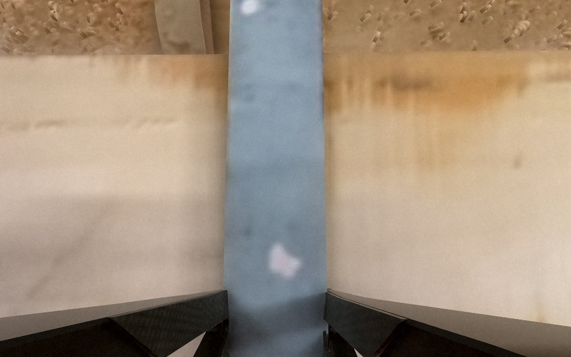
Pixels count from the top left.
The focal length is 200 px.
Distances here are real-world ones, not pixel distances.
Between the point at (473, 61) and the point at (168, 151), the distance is 160 mm.
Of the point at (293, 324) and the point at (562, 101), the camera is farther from the point at (562, 101).
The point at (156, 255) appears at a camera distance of 97 mm.
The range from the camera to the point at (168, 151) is 101 mm.
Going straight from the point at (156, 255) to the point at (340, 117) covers 112 mm.
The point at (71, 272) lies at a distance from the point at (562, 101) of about 256 mm.
